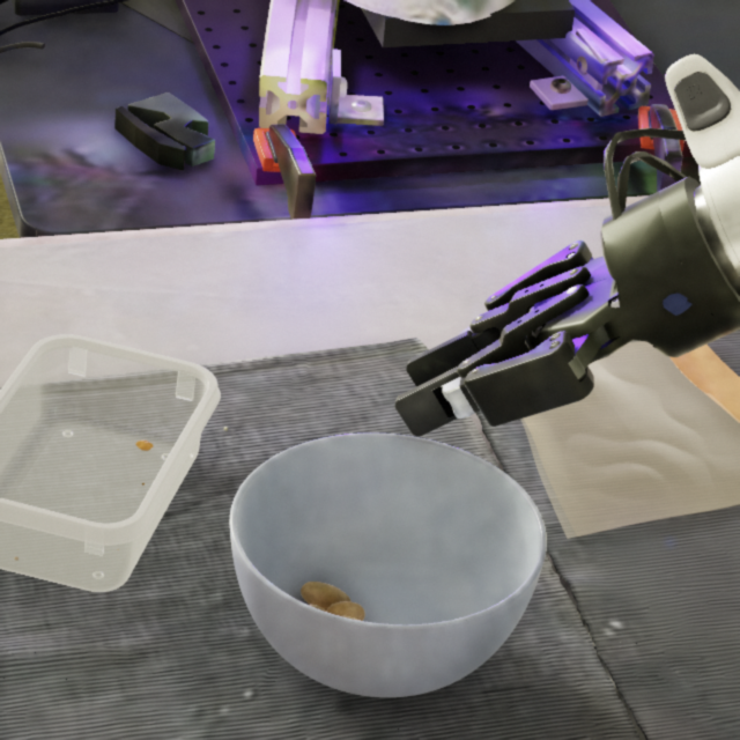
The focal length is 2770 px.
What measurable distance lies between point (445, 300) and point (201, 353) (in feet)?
0.512

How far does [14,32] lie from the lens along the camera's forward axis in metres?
1.883

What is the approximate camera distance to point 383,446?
136.7cm

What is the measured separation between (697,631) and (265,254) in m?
0.398

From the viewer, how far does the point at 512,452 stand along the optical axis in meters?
1.488

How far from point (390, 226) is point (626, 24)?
349 mm

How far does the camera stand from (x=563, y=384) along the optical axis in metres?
1.270

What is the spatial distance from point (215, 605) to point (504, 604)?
0.169m

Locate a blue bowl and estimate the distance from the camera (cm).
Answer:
(293, 522), 136.2 cm

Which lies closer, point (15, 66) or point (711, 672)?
point (711, 672)

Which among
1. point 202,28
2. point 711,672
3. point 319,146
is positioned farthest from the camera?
point 202,28

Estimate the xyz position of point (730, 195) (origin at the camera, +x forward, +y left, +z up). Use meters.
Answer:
(1.259, -0.164, 0.079)

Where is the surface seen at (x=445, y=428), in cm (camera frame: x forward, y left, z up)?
(150.1, -4.1, -3.2)

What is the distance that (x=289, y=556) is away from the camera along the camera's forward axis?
53.56 inches

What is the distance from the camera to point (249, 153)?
175.2 centimetres

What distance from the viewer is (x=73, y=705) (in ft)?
4.242

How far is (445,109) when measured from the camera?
181.7 cm

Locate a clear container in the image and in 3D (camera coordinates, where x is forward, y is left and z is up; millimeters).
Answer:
[93, 479], at (1436, 144, -57)

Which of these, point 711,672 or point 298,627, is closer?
point 298,627
